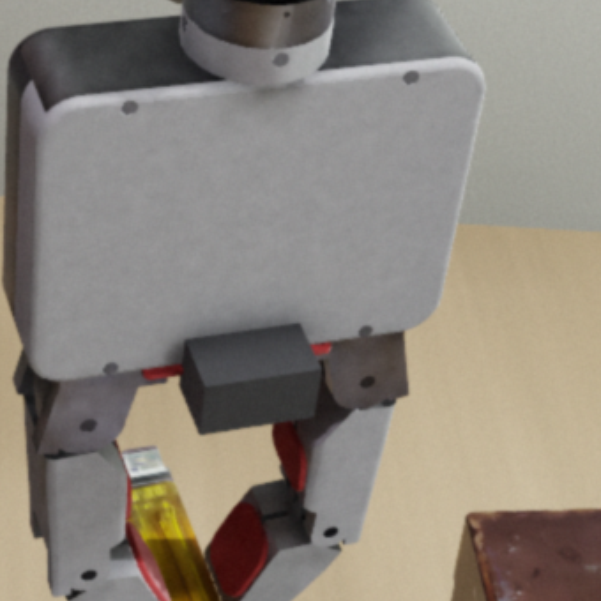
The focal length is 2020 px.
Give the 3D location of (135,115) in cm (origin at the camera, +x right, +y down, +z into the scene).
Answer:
(-4.9, -5.4, 59.5)

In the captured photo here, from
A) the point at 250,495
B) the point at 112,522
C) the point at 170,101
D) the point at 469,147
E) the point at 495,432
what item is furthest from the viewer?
the point at 495,432

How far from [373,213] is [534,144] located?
2100mm

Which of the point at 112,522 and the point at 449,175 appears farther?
the point at 112,522

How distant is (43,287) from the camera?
62.8cm

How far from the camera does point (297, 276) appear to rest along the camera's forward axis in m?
0.661

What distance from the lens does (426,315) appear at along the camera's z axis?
27.33 inches

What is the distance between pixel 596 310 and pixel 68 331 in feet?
6.830

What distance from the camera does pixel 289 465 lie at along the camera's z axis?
2.452 feet

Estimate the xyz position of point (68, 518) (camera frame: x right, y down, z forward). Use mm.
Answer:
(-81, 76, 706)

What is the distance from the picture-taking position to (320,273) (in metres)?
0.664

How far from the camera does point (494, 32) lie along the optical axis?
2619 millimetres

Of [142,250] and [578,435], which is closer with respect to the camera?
[142,250]

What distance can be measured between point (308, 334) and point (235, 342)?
0.029m

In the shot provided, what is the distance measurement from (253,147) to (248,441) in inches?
71.19

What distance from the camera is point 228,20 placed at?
588 millimetres

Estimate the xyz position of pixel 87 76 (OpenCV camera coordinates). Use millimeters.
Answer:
(-63, -66, 595)

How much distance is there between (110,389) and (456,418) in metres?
1.829

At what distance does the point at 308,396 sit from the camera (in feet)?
2.188

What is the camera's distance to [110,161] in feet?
1.980

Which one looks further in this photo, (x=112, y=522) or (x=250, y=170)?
(x=112, y=522)

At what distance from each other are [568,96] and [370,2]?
207.1 cm

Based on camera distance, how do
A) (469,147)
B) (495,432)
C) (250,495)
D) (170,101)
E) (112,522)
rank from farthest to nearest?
(495,432), (250,495), (112,522), (469,147), (170,101)
